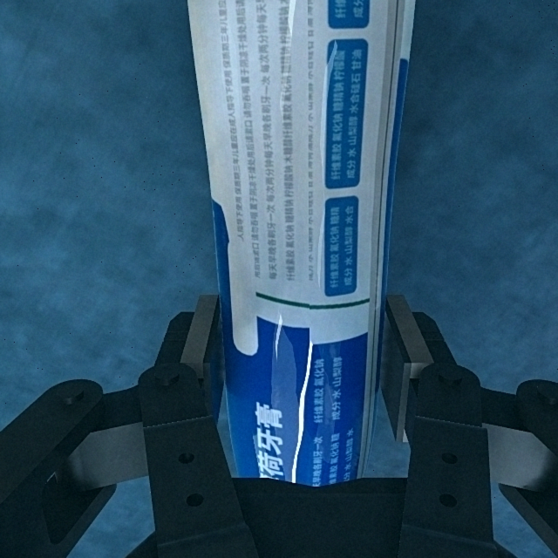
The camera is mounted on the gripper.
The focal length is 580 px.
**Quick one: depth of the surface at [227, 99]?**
124 mm.

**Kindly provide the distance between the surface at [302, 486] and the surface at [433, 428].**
24 mm.

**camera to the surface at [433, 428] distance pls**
98 mm.

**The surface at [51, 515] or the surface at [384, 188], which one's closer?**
The surface at [51, 515].

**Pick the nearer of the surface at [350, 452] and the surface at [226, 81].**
The surface at [226, 81].

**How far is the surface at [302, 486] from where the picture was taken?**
96 mm.

